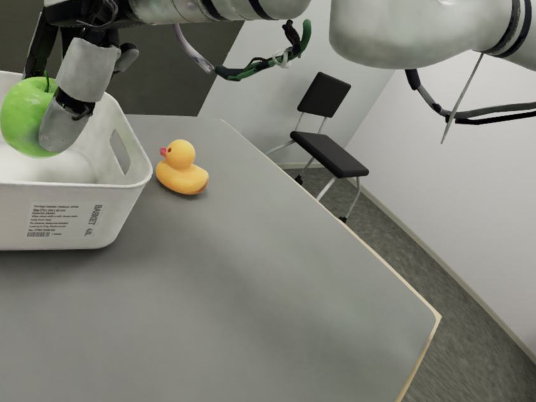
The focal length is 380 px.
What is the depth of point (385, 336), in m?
0.469
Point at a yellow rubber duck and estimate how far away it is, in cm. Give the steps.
Pixel: (190, 176)
Edge pixels: (167, 147), (193, 194)
Size in the image = √((193 - 167)² + (194 - 147)²) = 54 px
Real size ≈ 7.1 cm
Distance = focal length · real size / size in the image = 380 · 7.1 / 54 = 50.0 cm
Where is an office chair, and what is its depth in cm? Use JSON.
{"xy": [322, 81], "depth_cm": 208.9}
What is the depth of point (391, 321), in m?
0.505
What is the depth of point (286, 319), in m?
0.411
